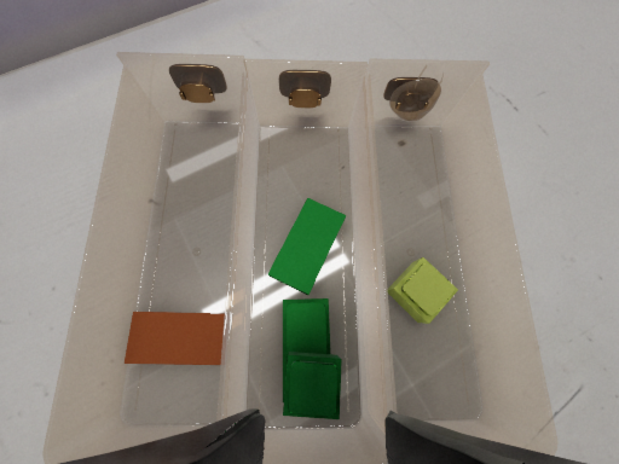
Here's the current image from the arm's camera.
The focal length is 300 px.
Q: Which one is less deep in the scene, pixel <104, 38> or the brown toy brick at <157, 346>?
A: The brown toy brick at <157, 346>
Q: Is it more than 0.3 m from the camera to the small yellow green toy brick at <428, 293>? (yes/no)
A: No
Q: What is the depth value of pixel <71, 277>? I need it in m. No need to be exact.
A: ~0.22 m
